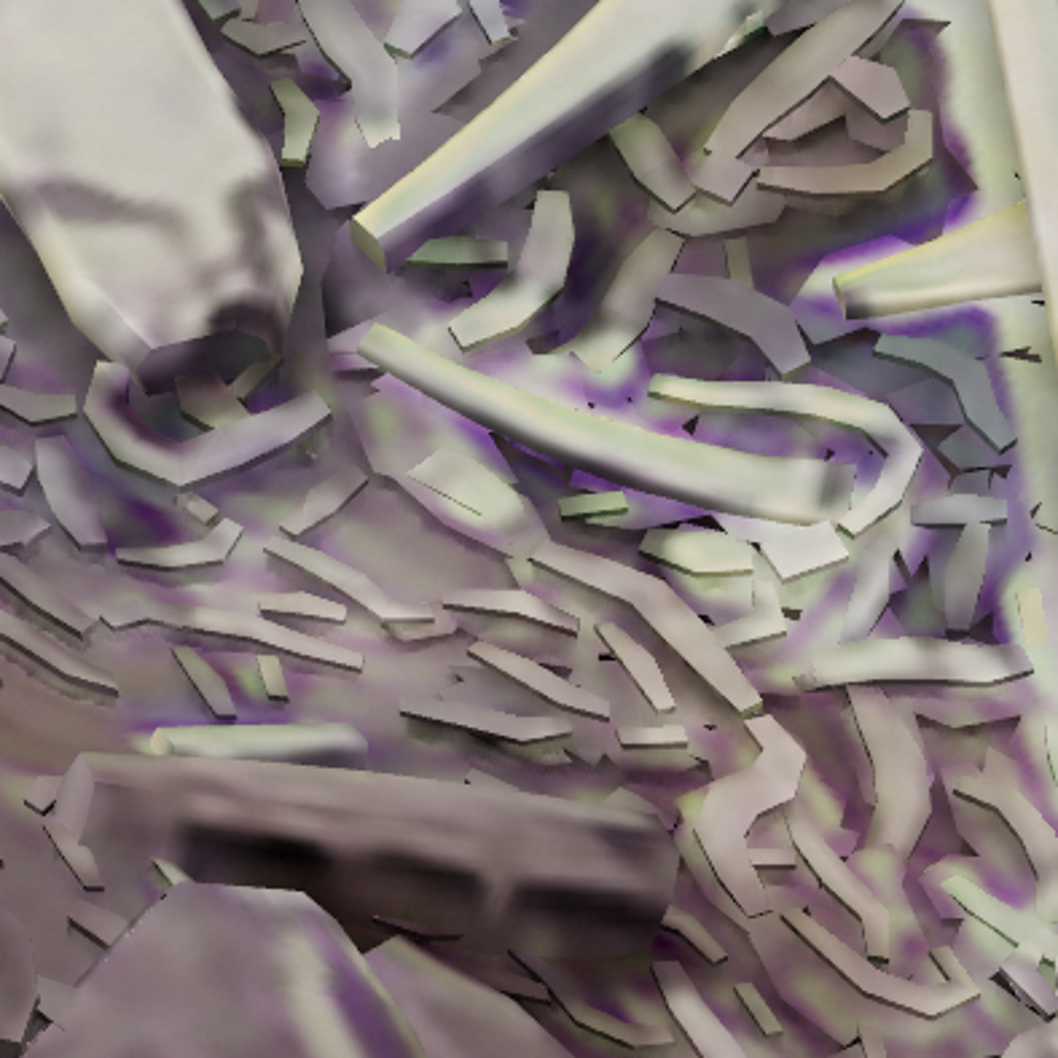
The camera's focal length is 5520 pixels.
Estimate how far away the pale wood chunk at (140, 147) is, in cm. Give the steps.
Physical size ~ 2.9 cm
Edge pixels: (16, 221), (233, 94)
Size in pixels = sqrt((233 - 16)**2 + (221 - 94)**2) = 251 px
Distance = focal length * physical size / size in pixels = 5520 * 2.9 / 251 = 63.8 cm
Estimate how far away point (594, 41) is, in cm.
63.8
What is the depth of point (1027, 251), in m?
0.63
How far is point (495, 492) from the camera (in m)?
0.62
